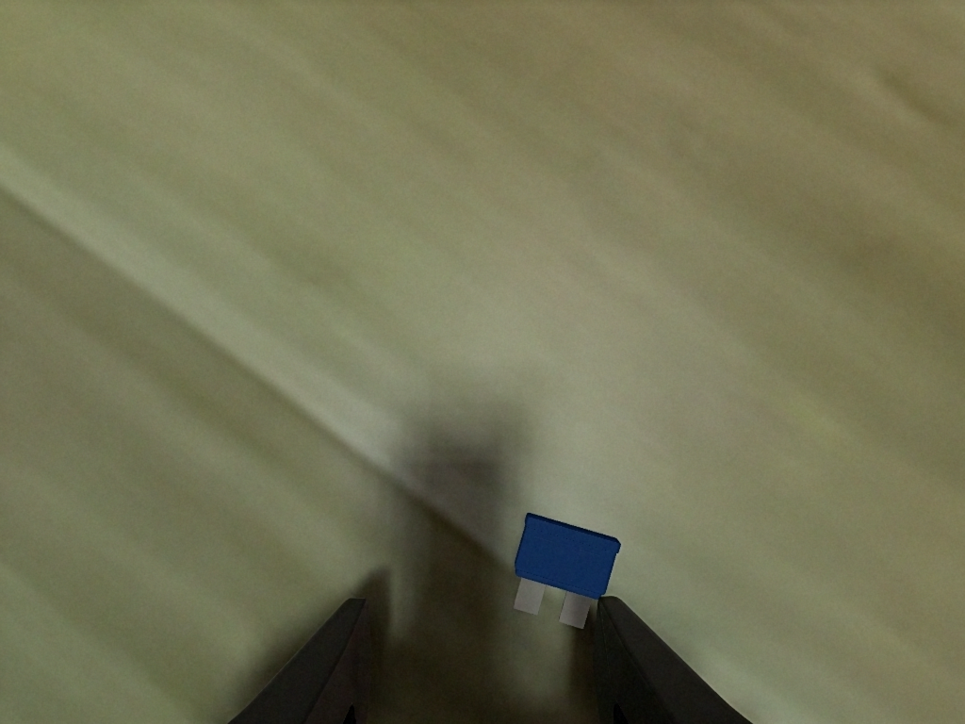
Tell me the along-axis distance from the gripper's tips to the spot at (578, 615). Answer in cm.
Answer:
around 1.9 centimetres
In this picture, the blue blade fuse is left of the gripper or right?
Answer:
right
Does the end effector need a leftward or rightward shift to align with the spot at (578, 615)?
Answer:
right
I want to know the distance between the gripper fingertips and the spot at (571, 593). Answer in cm.
Answer:
around 2.9 centimetres
